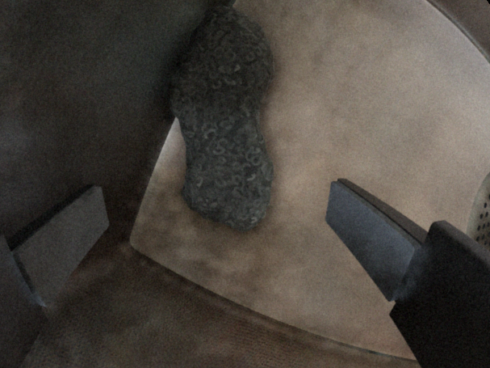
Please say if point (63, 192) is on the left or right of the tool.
left
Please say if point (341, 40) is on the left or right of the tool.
right
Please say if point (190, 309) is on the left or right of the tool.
left
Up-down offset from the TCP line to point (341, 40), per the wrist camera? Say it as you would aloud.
ninety-three millimetres up
